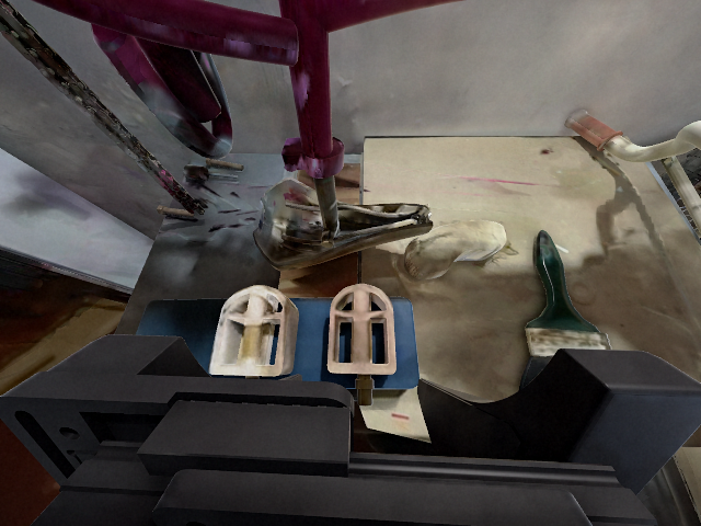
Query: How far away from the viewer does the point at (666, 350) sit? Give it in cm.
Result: 28.2 centimetres or so.
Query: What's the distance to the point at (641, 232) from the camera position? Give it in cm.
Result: Depth: 34.5 centimetres.
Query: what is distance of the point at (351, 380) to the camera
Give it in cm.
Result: I'd say 22.0 centimetres.
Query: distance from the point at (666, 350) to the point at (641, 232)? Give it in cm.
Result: I'd say 17.1 centimetres.
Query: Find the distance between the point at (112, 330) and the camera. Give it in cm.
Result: The depth is 99.9 centimetres.
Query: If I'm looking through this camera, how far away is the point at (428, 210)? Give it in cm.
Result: Roughly 26.6 centimetres from the viewpoint.
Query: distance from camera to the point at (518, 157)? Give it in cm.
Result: 41.0 centimetres, roughly.
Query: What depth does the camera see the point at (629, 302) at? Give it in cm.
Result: Roughly 30.5 centimetres from the viewpoint.
